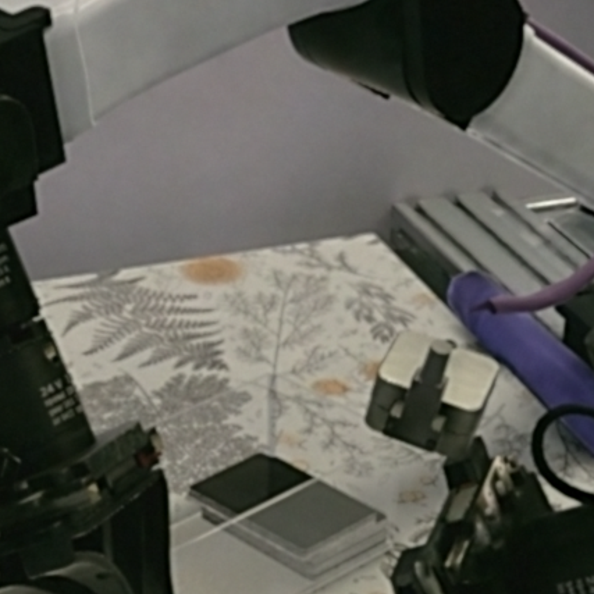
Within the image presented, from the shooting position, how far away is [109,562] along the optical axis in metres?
0.81

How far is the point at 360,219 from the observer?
1.46 metres

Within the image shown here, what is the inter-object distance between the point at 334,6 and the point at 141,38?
0.338ft

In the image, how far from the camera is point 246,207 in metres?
1.42

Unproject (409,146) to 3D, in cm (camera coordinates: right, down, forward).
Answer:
(7.8, -10.4, 145.0)

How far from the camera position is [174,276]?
4.441 ft

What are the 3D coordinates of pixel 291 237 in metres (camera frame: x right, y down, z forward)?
(-0.004, -0.041, 1.446)

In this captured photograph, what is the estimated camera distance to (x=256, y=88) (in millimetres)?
1389

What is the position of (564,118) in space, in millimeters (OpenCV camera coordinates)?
(130, -86, 1011)

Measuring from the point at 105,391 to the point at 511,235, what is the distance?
13.61 inches

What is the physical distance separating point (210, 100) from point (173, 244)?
10.3 cm

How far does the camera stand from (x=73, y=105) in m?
0.79

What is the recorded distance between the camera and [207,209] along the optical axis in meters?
1.41

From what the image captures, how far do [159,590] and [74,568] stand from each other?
0.08m

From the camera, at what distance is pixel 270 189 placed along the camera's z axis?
1424mm

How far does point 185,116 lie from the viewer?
1.38m
